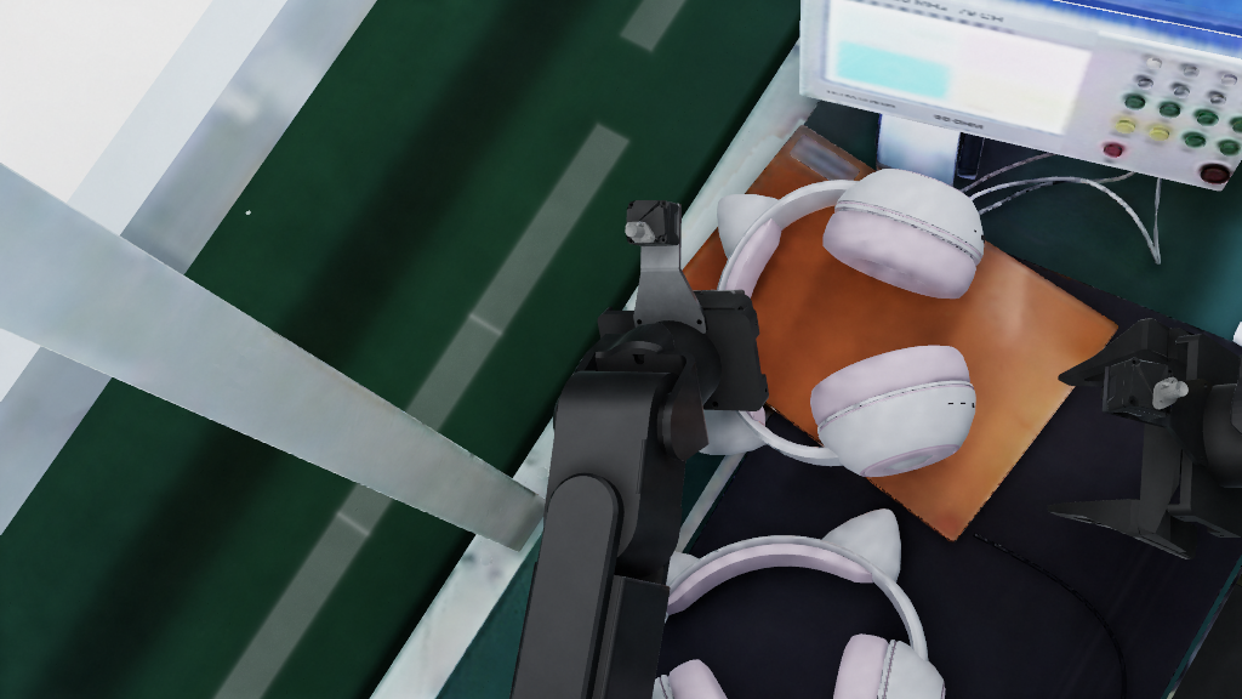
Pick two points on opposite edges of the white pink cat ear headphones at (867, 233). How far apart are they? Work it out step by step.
Physical size: about 17.7 cm
Opposite edges: (719, 233), (983, 233)
Size in the image = 983 - 719 = 264 px
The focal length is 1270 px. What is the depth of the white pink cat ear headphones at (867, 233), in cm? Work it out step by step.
Depth = focal length * physical size / size in the image = 1270 * 17.7 / 264 = 85.1 cm
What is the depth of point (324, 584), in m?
0.939
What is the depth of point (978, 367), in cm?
86.8
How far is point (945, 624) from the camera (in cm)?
83.7
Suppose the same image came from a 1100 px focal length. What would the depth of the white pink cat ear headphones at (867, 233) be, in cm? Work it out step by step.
Depth = focal length * physical size / size in the image = 1100 * 17.7 / 264 = 73.8 cm
